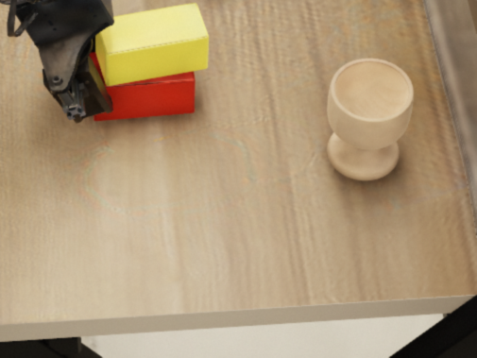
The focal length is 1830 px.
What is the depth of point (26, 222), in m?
1.045
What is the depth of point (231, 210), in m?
1.052
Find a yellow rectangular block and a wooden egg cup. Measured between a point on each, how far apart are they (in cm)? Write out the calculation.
Yellow rectangular block: pixel (168, 41), depth: about 105.1 cm
Wooden egg cup: pixel (362, 140), depth: about 103.2 cm
Offset across the image: about 12.3 cm
Depth offset = 105.1 - 103.2 = 1.9 cm
Straight-line distance = sqrt(offset across the image^2 + depth offset^2) = sqrt(12.3^2 + 1.9^2) = 12.4 cm
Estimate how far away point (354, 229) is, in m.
1.045
